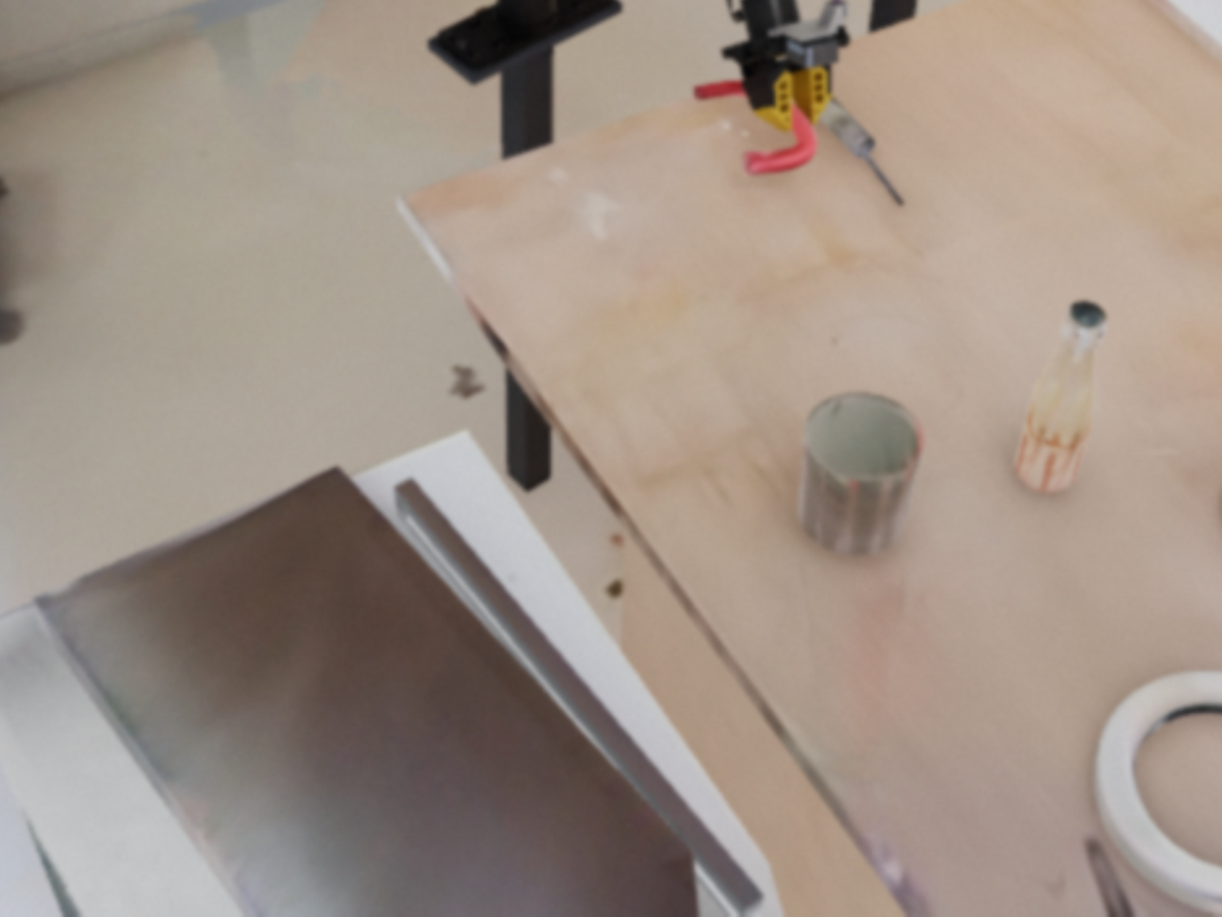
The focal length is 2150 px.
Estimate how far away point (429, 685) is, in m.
1.758
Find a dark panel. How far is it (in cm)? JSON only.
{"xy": [424, 730], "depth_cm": 172.3}
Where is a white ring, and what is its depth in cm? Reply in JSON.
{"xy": [1139, 834], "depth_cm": 167.8}
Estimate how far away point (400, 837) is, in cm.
164.6
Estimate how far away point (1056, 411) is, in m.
1.859
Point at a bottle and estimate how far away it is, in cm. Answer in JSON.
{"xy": [1045, 427], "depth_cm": 187.6}
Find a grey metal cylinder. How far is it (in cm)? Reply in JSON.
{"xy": [881, 450], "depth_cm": 181.8}
